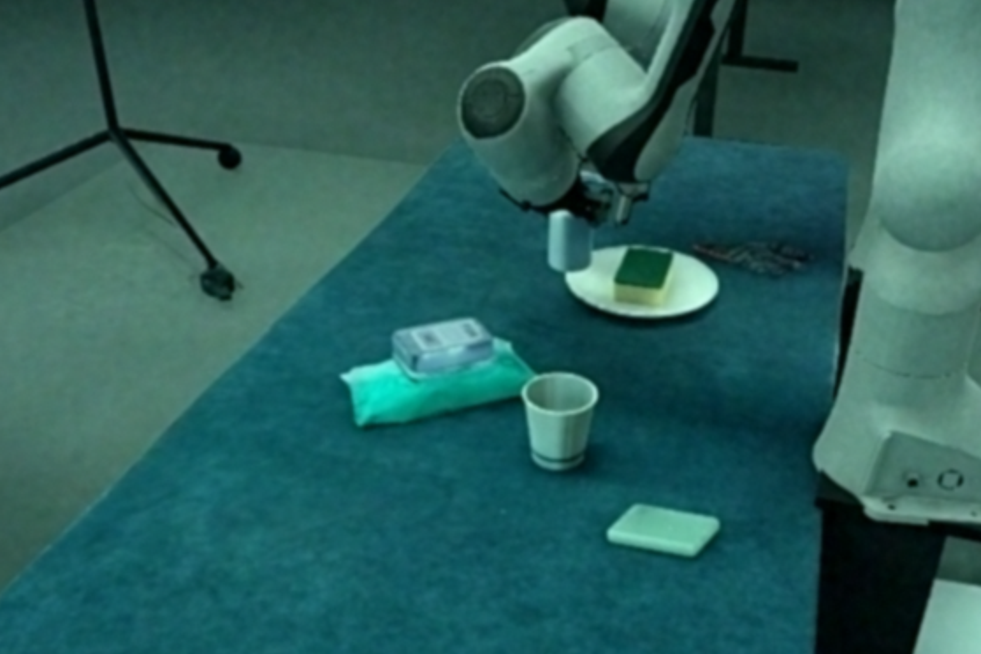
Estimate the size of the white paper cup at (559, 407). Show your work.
Real size ≈ 9.7 cm
Opposite edges: (559, 374), (559, 468)
Size in the image = 468 - 374 = 94 px
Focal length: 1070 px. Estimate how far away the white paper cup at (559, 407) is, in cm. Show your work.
Depth = focal length * real size / size in the image = 1070 * 9.7 / 94 = 110.4 cm
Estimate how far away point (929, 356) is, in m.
0.979
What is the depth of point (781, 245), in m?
1.555
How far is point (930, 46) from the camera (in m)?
0.848
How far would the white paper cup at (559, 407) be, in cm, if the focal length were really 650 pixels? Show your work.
Depth = focal length * real size / size in the image = 650 * 9.7 / 94 = 67.1 cm
